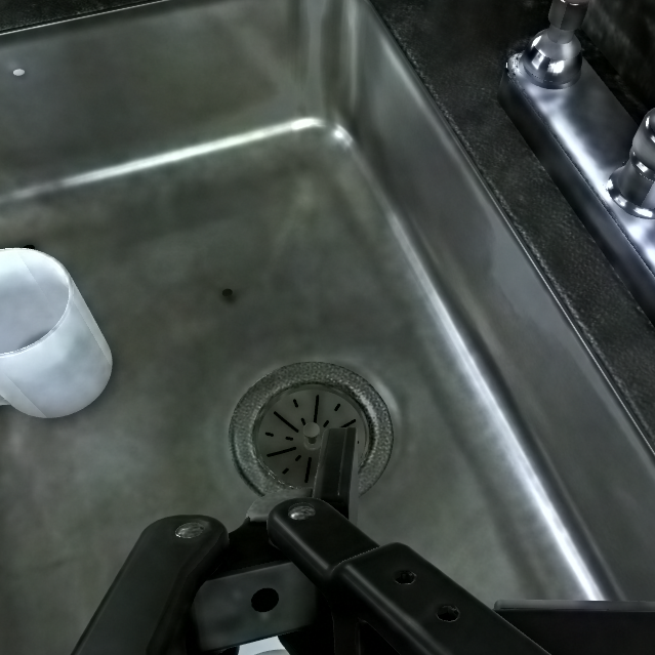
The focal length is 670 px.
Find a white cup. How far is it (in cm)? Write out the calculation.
Position in the image: (3, 332)
Opposite edges: (13, 406), (19, 248)
Apparent span = sqrt((19 - 13)**2 + (406 - 248)**2) = 158 px
Actual span ~ 10.0 cm
Depth = focal length * actual span / apparent span = 670 * 10.0 / 158 = 42.4 cm
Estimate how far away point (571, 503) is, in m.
0.402
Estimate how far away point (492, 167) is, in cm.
38.1
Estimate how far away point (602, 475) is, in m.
0.358
